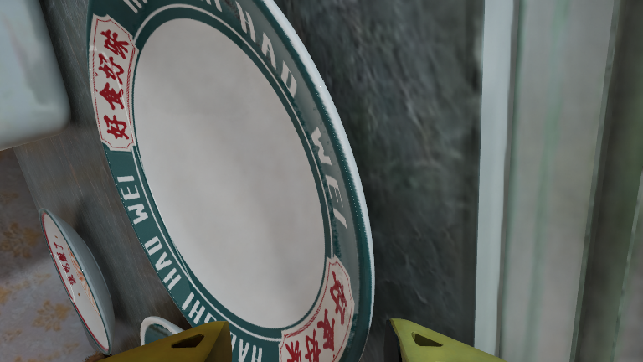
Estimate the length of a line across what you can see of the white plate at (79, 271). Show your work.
Real size ≈ 15.3 cm
Edges: (47, 209), (113, 341)
Size in pixels = √((113 − 47)² + (341 − 209)²) = 148 px
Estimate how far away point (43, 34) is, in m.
0.285
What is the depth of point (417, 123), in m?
0.104
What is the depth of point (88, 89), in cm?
27.6
